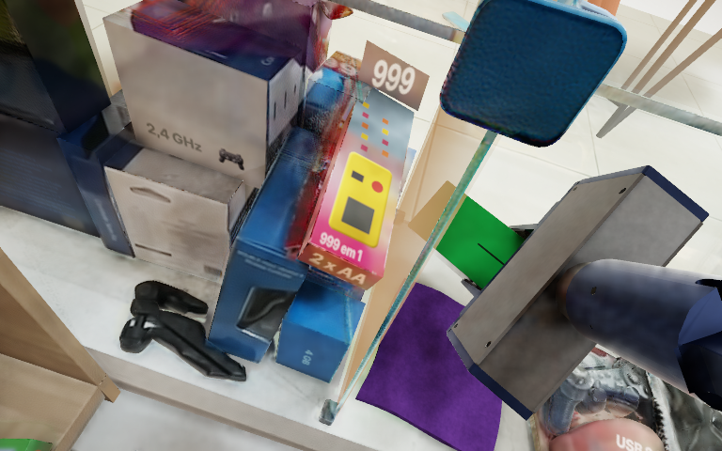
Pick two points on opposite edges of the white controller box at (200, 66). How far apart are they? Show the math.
Physical size ~ 13.8 cm
Endpoints: (167, 153), (220, 17)
Apparent size = sqrt((220 - 167)**2 + (153 - 17)**2) = 146 px
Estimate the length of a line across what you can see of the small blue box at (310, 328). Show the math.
Physical size ~ 6.6 cm
Endpoints: (282, 317), (350, 344)
Apparent size = sqrt((350 - 282)**2 + (344 - 317)**2) = 73 px
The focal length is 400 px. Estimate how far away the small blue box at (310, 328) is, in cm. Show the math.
Depth = focal length * physical size / apparent size = 400 * 6.6 / 73 = 36.2 cm
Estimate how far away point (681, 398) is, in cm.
44.4
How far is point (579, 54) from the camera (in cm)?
10.5
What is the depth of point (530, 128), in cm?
12.4
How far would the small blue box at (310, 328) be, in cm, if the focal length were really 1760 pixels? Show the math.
Depth = focal length * physical size / apparent size = 1760 * 6.6 / 73 = 159.1 cm
